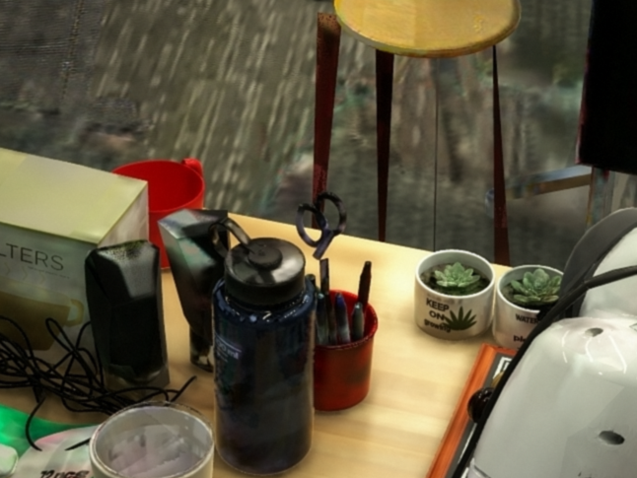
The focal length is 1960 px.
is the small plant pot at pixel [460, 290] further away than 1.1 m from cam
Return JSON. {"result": true}
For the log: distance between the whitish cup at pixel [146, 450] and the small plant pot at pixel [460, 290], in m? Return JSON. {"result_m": 0.4}
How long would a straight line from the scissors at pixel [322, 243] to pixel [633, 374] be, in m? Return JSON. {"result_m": 0.7}
